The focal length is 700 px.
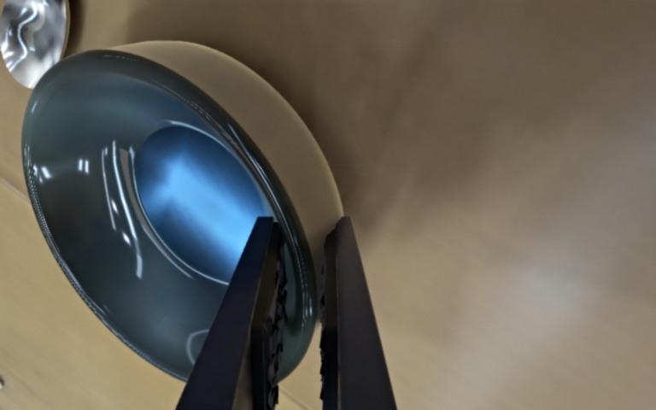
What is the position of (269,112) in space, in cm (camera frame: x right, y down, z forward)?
(-1.2, -1.9, 14.5)

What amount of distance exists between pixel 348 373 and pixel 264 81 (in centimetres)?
7.8

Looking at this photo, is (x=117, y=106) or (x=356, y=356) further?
(x=117, y=106)

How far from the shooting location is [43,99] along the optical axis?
0.16 meters

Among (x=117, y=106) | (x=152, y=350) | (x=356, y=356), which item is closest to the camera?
(x=356, y=356)

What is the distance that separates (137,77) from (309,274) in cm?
5.3

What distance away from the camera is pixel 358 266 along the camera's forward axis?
13.2 centimetres

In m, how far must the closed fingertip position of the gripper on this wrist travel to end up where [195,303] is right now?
0.05

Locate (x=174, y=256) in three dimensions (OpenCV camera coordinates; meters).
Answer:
(-0.043, 0.014, 0.196)

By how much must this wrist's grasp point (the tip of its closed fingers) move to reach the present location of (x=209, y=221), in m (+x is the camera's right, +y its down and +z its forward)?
(-0.025, -0.011, 0.018)

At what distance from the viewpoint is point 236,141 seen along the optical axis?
0.14 meters

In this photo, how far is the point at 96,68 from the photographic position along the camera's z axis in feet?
0.48

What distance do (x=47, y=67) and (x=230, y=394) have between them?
15.7 cm

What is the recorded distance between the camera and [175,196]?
18.4cm

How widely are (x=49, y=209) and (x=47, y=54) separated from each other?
54 millimetres

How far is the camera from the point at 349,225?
153mm

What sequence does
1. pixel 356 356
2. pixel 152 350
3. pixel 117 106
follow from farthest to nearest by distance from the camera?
pixel 152 350
pixel 117 106
pixel 356 356

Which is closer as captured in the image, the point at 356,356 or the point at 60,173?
the point at 356,356

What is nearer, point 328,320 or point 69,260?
point 328,320

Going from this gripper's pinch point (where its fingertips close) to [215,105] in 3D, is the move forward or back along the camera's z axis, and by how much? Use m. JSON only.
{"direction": "back", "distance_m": 0.027}

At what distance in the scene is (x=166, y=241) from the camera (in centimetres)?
19.5

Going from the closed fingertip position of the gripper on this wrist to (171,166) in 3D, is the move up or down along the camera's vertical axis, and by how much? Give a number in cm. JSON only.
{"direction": "up", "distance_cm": 2.5}

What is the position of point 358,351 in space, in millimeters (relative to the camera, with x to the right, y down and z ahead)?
(4, 21, 102)

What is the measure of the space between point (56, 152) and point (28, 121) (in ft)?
0.04

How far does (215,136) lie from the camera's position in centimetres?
16.5

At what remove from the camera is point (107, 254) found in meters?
0.20
